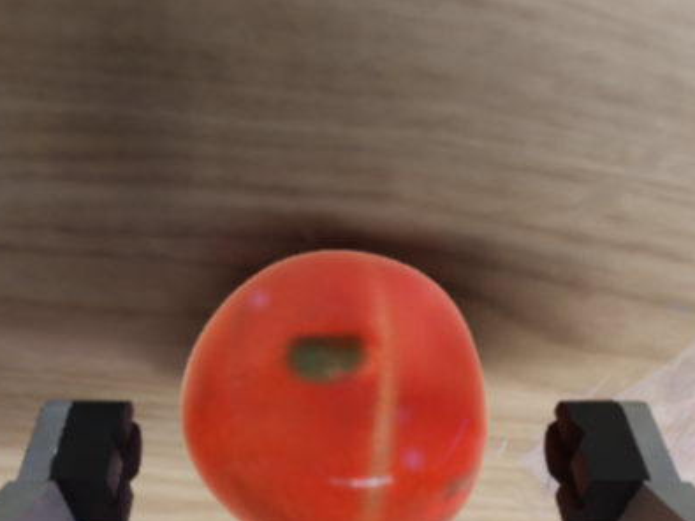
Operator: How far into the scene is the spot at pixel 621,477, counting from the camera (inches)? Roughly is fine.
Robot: 4
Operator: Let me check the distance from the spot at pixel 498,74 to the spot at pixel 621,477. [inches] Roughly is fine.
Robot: 3
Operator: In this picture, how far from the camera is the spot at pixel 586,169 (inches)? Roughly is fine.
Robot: 5
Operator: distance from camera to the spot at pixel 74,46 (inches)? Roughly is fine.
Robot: 4
